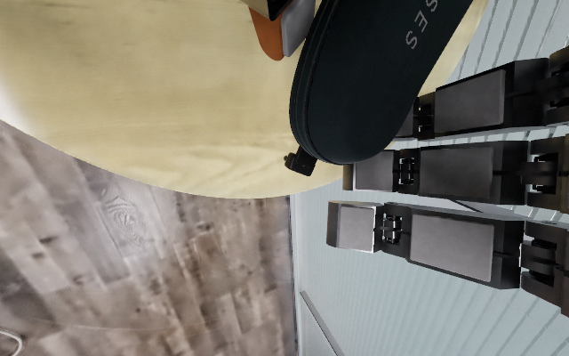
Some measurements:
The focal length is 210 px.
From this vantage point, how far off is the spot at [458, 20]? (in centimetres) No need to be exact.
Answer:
11 cm
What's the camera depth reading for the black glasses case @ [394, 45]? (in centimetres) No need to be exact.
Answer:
9 cm
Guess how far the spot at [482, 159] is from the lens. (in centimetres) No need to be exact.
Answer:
11 cm
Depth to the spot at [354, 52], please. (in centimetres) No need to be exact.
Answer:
9 cm
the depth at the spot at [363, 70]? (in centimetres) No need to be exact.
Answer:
9 cm
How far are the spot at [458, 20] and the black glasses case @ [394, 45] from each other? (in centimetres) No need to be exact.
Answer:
5 cm
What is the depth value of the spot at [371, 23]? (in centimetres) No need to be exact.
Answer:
9 cm
